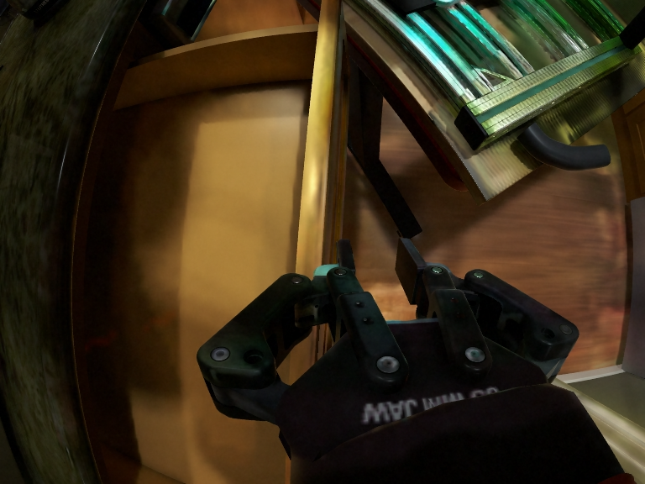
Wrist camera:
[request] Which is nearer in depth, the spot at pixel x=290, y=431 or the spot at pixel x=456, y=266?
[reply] That's the spot at pixel x=290, y=431.
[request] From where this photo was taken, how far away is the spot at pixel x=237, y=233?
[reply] The spot at pixel x=237, y=233 sits about 12.9 inches away.
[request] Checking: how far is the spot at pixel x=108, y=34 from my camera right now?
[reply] It's 7.9 inches away.
